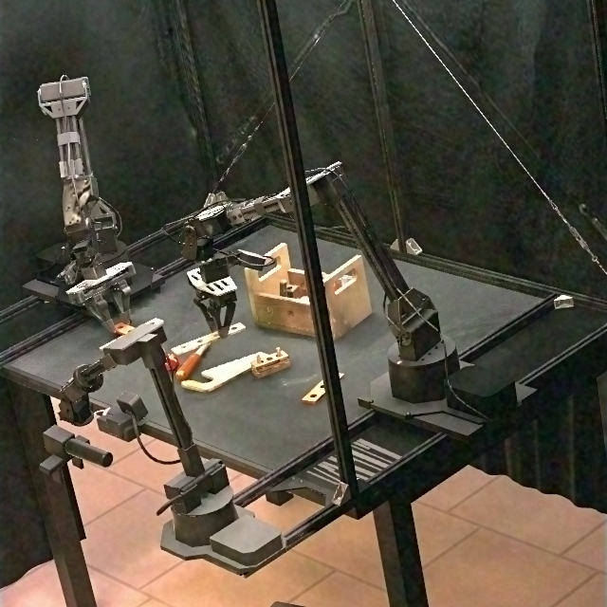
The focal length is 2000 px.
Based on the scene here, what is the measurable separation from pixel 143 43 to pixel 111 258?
20.32 inches

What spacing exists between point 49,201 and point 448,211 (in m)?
0.895

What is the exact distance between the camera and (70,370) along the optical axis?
13.027ft

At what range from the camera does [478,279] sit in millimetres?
4017

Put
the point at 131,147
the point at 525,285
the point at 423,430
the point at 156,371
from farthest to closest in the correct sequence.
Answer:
the point at 131,147, the point at 525,285, the point at 423,430, the point at 156,371

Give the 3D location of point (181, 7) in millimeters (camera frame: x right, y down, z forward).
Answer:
(-267, -650, 4380)

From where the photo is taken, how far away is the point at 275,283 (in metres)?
4.021

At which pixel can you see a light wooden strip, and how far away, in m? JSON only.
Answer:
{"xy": [207, 340], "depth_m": 3.819}

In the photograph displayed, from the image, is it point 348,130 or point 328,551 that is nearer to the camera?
point 348,130

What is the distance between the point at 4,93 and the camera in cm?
422.4

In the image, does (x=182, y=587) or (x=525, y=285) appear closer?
(x=525, y=285)

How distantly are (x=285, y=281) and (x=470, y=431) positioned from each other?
0.663m

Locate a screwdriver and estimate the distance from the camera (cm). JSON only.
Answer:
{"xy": [180, 373], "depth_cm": 383.4}

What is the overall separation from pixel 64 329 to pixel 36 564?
658 mm

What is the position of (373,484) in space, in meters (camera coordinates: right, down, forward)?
(0.116, 0.302, 3.339)

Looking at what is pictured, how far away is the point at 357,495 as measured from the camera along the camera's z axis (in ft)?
10.883

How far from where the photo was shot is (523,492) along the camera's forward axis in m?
4.716

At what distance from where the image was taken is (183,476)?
3245mm

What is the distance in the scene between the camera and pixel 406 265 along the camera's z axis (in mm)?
4148
